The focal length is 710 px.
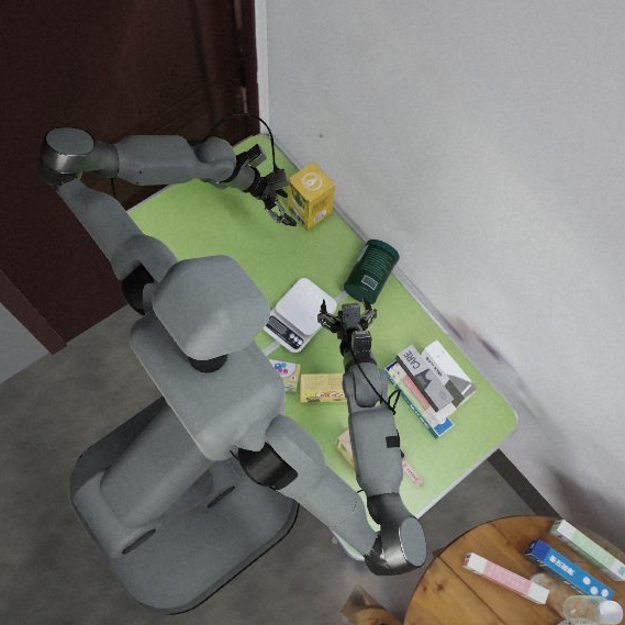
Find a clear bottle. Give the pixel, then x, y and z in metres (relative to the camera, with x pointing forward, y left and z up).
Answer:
(584, 616), at (1.611, -0.627, -0.700)

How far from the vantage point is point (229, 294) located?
1.078 m

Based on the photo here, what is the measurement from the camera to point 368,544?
1383 millimetres

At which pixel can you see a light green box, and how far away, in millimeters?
[604, 562], 1729 millimeters

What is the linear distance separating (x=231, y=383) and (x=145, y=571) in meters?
1.010

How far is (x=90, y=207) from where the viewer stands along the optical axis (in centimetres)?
143.3

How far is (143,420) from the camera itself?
2.183 m

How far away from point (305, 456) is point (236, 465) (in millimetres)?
910

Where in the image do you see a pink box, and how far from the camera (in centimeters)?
(481, 566), 171.8 centimeters

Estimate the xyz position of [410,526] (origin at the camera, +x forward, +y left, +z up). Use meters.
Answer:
(1.406, -0.196, -0.429)

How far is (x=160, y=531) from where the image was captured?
6.750 feet

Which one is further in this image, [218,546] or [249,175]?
[218,546]

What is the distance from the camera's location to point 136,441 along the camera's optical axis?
1.696 meters

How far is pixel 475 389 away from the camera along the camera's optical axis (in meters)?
1.800

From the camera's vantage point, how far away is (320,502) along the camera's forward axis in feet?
4.332

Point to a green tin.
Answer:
[377,272]

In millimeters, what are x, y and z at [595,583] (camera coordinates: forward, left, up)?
(1711, -692, -663)

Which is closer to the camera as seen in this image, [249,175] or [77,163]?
[77,163]

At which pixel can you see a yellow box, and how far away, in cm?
[302,202], 199.0 cm

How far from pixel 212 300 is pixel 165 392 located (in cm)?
32.6

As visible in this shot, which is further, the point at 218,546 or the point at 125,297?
the point at 218,546

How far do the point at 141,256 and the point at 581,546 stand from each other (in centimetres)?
126.9

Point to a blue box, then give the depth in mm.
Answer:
(543, 554), 1732 mm
